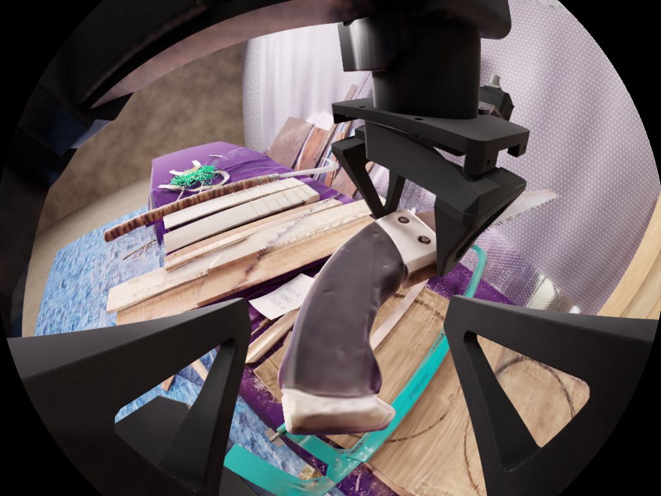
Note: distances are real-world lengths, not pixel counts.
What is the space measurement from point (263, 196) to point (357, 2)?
0.559 m

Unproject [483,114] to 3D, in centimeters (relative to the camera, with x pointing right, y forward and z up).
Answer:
(8.3, 9.2, 7.2)

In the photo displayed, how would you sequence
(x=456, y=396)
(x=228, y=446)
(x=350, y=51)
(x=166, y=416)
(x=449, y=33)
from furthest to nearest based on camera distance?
1. (x=228, y=446)
2. (x=166, y=416)
3. (x=456, y=396)
4. (x=350, y=51)
5. (x=449, y=33)

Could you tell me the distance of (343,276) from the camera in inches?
5.02

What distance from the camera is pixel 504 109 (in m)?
0.116

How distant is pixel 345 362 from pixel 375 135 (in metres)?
0.105

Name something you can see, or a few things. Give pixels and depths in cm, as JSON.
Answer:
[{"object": "long pale plank", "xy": [356, 211], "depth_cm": 53.6}, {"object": "hand saw", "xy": [328, 389], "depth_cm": 7.9}, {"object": "long brown rod", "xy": [129, 228], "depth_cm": 41.4}, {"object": "leaning wooden planks", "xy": [297, 135], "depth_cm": 147.5}]

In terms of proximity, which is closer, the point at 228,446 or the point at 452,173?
the point at 452,173

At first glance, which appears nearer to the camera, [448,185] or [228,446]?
[448,185]

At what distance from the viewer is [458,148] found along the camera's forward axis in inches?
2.63

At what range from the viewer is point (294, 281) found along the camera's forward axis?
387 mm

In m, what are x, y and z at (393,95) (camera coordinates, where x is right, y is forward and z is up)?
(0.028, 0.085, 0.067)

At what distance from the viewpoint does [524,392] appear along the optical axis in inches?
6.80

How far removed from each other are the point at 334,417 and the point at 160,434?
0.642 meters

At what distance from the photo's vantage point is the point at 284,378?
0.269 feet

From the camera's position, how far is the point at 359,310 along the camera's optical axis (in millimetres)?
109

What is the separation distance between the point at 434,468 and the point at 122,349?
0.876ft

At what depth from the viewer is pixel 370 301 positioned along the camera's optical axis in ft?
0.372
